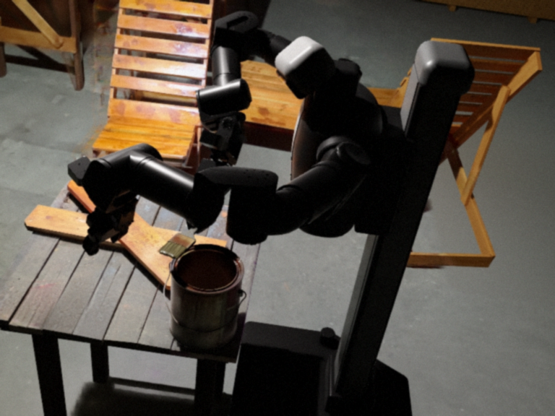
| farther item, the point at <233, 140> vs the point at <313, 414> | The point at <313, 414>. |
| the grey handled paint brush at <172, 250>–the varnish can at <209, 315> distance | 0.6 feet. |
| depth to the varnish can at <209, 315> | 4.7 feet. |
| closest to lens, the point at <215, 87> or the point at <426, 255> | The point at <215, 87>. |
